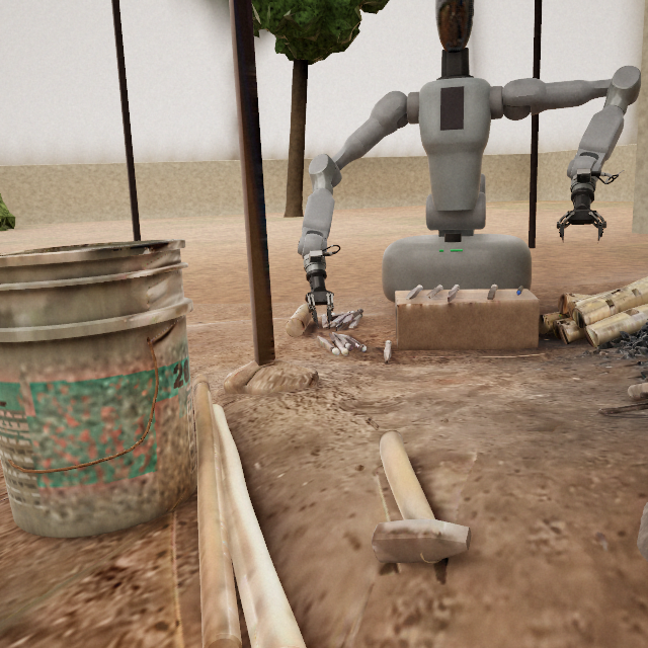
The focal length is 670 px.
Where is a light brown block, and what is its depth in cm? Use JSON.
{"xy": [514, 326], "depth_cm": 192.2}
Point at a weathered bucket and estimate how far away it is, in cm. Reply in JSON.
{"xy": [65, 472], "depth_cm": 89.8}
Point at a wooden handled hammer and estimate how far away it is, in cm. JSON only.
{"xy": [403, 535], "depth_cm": 75.0}
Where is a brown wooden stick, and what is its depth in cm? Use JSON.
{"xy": [223, 605], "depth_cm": 68.2}
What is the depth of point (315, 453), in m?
1.130
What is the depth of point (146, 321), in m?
0.900
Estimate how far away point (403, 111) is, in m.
2.420
